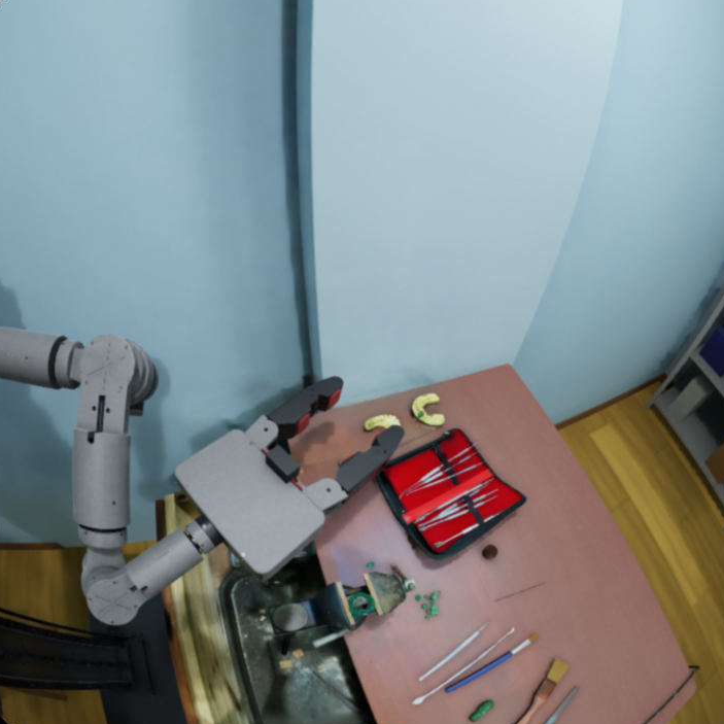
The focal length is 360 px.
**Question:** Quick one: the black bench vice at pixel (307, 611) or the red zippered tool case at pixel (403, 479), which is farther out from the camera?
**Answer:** red zippered tool case

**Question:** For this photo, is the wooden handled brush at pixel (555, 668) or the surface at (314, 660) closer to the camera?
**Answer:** wooden handled brush at pixel (555, 668)

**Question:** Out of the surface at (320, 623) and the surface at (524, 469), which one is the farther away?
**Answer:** surface at (524, 469)

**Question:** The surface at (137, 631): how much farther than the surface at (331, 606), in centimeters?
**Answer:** 31.7

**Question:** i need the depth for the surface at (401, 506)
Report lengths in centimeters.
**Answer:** 55.5

